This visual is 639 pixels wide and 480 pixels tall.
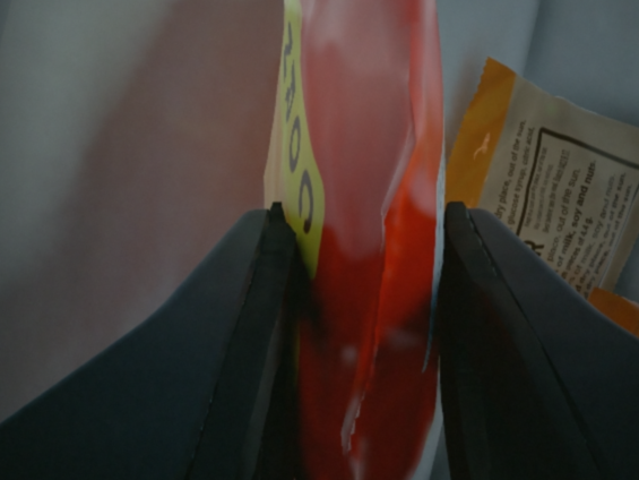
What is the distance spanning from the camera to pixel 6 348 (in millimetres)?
123

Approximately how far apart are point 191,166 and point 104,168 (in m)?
0.020

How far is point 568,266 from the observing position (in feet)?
0.875

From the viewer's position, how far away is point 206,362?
0.069m

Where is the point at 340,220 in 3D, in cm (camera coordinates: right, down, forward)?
(0.2, -0.2, 8.4)

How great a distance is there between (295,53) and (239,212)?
0.061 metres

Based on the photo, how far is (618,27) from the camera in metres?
0.298

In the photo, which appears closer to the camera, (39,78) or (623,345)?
(623,345)

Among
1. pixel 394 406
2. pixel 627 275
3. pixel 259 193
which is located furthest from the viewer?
pixel 627 275

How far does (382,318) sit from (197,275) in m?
0.016

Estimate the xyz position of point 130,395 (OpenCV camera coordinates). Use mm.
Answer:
(-12, 10, 64)

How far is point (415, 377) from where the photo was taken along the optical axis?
0.094 metres

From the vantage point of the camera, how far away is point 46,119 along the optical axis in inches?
4.78

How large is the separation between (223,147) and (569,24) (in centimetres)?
17.8

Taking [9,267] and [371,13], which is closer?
[371,13]

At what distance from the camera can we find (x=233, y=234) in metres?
0.099

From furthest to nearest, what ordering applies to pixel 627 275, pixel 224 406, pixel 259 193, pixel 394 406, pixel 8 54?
pixel 627 275, pixel 259 193, pixel 8 54, pixel 394 406, pixel 224 406

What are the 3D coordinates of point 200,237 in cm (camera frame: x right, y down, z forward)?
(-1.8, 0.0, 15.8)

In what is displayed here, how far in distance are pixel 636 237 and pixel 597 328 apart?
0.222 m

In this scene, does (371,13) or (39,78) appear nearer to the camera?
(371,13)

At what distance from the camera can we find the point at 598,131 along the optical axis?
0.266 m

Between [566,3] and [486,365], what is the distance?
0.240 metres

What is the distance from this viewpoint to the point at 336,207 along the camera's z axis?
0.085 meters
